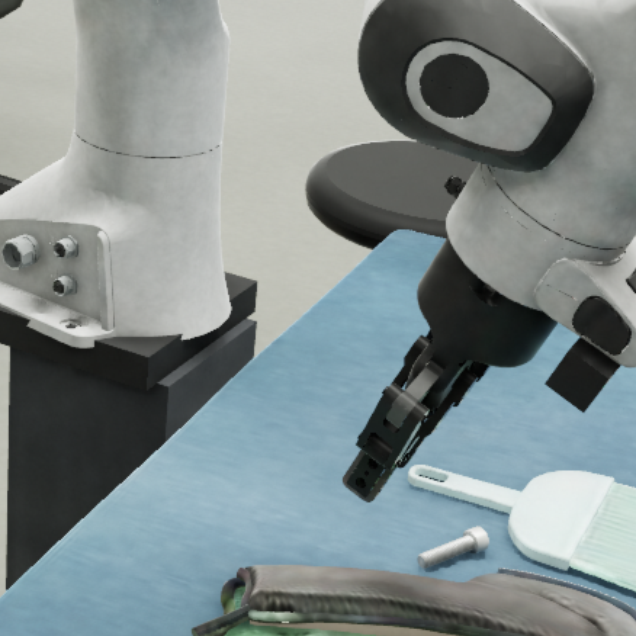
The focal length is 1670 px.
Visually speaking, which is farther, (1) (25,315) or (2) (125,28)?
(1) (25,315)

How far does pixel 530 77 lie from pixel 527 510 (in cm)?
40.9

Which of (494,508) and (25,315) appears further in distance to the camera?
(25,315)

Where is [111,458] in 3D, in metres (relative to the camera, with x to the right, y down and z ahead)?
(-0.158, 0.107, 1.282)

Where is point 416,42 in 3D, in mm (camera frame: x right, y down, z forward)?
(45, -126, 769)

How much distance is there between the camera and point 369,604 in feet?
3.126

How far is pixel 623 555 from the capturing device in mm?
1060

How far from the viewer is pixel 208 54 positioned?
1186mm

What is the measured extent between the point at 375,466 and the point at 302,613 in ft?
0.310

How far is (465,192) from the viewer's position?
865 mm

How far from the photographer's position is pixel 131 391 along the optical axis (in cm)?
125.1

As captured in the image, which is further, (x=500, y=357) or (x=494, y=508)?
(x=494, y=508)

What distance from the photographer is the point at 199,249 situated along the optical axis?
4.097 feet

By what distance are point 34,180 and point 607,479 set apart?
0.484 metres

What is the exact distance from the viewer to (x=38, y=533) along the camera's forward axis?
4.409 feet

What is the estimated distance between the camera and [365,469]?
945mm

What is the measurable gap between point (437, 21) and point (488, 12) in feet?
0.077

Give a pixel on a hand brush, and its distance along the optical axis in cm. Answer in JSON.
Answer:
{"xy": [588, 536], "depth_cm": 107.7}
